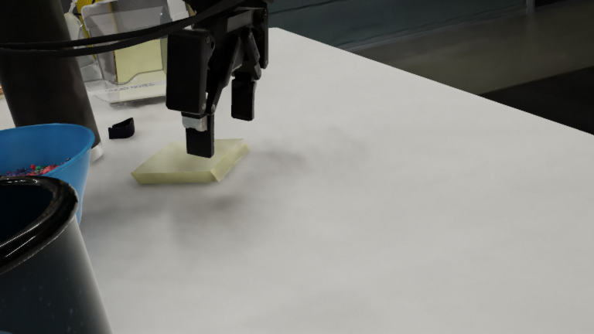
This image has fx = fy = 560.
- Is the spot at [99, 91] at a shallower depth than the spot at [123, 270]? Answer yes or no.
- no
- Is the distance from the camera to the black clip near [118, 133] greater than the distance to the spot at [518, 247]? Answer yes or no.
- yes
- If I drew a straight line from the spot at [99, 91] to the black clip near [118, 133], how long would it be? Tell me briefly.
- About 9.6 centimetres apart.
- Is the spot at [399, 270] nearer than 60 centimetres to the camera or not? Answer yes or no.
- yes
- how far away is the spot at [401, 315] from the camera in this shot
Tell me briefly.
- 27.0 centimetres from the camera.
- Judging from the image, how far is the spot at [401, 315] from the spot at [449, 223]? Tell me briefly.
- That's roughly 9.4 centimetres.
